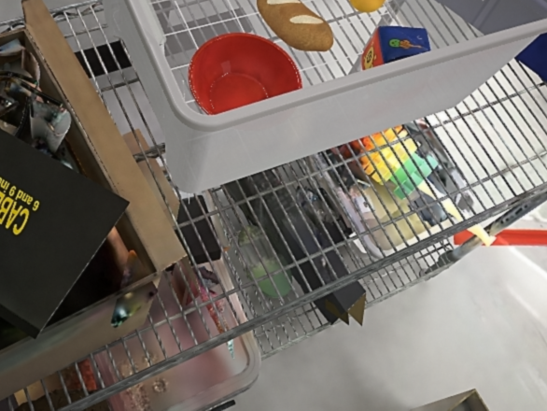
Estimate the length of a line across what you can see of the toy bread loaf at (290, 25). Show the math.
True span ≈ 6.2 cm
Endpoints: (280, 39), (306, 6)
Span in the image = √((306 − 280)² + (39 − 6)²) = 42 px
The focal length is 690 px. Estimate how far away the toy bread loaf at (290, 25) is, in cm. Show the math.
Depth = focal length × true span ÷ span in the image = 690 × 6.2 ÷ 42 = 101.9 cm
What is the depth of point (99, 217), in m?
0.634
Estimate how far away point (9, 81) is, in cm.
70.0
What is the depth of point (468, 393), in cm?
130.0
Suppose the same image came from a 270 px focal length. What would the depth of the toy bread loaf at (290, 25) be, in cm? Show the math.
Depth = focal length × true span ÷ span in the image = 270 × 6.2 ÷ 42 = 39.9 cm
